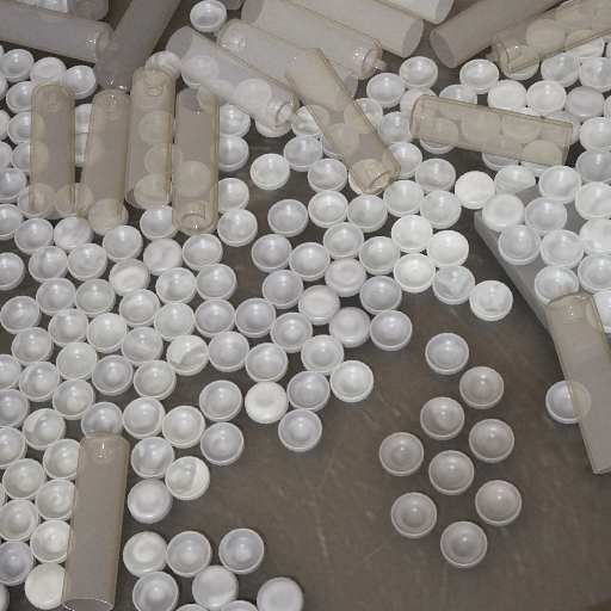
- please estimate depth for the spot at pixel column 218, row 207
Use a full sentence.
- The range from the camera to the spot at pixel column 218, row 207 is 439 millimeters.
- Work out how far the white cap located at column 419, row 267 is from the spot at pixel column 117, row 352. Use a full sentence.
- The vector from the white cap located at column 419, row 267 to the spot at pixel column 117, row 352 has a length of 97 millimeters.
- Tell me the distance between the spot at pixel column 283, row 203 and the spot at pixel column 386, row 443. Use a full sentence.
- Going straight from the spot at pixel column 283, row 203 to the spot at pixel column 386, row 443 covers 90 millimeters.
- In this picture, how far from the camera is the white cap located at column 419, row 267? Use a full sentence.
- The z-distance from the camera to the white cap located at column 419, row 267 is 421 millimeters.
